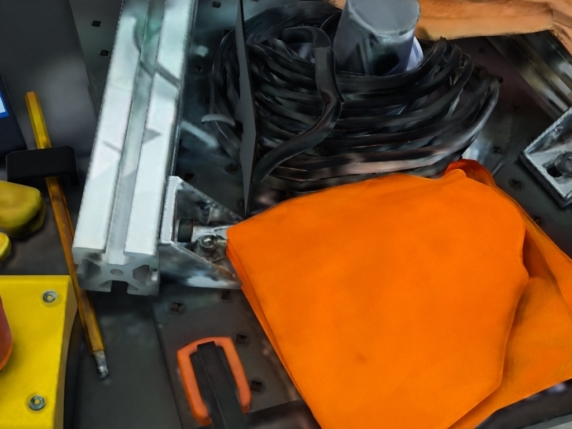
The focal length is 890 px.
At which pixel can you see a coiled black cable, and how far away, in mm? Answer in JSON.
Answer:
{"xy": [275, 24], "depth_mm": 524}

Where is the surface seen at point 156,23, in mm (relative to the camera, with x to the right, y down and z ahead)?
(-74, -110, 508)

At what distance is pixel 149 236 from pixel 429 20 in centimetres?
21.2

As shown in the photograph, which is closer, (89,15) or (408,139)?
(408,139)

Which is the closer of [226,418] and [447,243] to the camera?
[226,418]

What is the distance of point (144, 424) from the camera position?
16.43 inches

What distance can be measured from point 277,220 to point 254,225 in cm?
1.2

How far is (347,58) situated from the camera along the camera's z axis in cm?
48.3

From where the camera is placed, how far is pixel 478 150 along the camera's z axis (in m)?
0.513

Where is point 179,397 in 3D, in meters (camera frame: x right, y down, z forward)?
(-0.049, 0.085, 0.413)

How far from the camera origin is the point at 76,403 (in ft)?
1.379

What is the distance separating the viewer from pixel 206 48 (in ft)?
1.770

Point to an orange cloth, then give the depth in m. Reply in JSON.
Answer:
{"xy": [320, 277], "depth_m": 0.428}

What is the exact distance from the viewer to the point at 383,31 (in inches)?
18.16

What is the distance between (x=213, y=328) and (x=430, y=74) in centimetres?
19.0

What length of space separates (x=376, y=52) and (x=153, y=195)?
0.467ft

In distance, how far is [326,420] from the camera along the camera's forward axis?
1.321ft

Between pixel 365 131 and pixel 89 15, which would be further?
pixel 89 15

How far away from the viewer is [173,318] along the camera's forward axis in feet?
1.428

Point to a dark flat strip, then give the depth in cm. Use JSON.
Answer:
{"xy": [248, 135], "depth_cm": 43.8}
